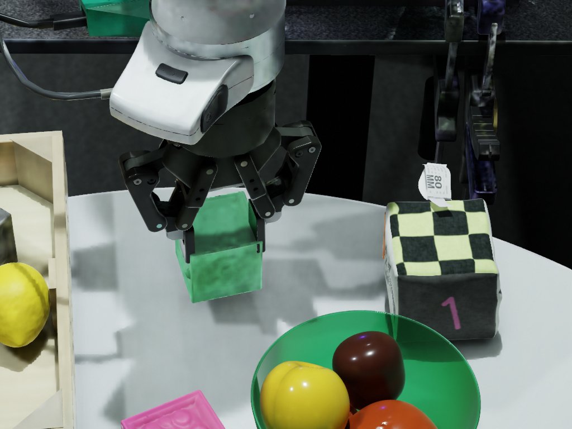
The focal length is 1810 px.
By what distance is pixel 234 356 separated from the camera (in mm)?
1332

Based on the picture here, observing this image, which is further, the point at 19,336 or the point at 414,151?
the point at 414,151

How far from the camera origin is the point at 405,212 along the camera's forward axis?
132.8cm

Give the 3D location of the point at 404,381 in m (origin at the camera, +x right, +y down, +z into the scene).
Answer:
(0.082, 0.116, 1.250)

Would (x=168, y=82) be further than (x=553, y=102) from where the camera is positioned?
No

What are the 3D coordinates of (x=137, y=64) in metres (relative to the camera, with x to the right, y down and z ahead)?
(-0.094, -0.095, 1.145)

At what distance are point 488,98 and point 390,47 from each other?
9.4 cm

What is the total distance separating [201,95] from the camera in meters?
1.126

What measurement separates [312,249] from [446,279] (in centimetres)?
15.5

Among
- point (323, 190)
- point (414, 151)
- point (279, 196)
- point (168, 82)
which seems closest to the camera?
point (168, 82)

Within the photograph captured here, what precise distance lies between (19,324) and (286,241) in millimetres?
233

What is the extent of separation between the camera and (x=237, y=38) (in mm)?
1128

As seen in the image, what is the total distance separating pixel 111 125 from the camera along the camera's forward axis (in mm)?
2595

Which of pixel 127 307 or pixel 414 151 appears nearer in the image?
pixel 127 307

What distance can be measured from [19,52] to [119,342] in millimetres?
303

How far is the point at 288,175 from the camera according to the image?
4.257ft

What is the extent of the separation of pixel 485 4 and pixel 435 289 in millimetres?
289

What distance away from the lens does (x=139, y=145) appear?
256.6 centimetres

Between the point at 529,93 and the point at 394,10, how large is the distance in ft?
3.770

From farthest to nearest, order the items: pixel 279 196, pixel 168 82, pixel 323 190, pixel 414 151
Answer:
pixel 414 151
pixel 323 190
pixel 279 196
pixel 168 82

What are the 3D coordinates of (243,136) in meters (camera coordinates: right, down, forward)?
(-0.028, -0.052, 1.198)

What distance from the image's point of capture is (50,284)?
4.292ft

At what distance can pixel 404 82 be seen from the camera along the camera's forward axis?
266.8 centimetres
